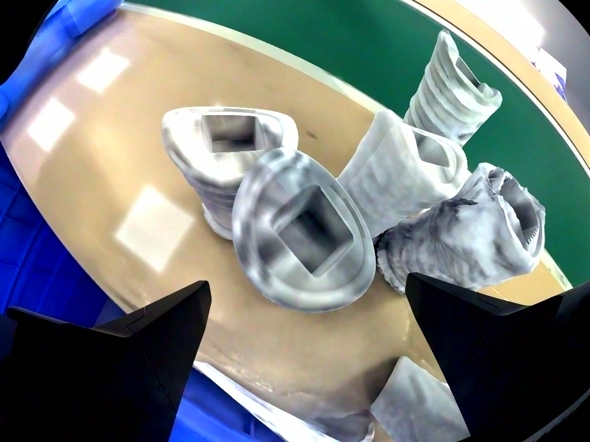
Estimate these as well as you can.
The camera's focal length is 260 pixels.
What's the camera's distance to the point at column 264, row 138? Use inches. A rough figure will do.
4

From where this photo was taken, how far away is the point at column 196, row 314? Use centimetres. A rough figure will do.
9

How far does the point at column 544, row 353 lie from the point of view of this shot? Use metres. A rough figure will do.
0.04

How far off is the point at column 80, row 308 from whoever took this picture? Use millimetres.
674

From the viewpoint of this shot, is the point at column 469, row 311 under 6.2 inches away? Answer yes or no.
yes

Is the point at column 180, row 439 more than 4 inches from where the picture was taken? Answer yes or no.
yes

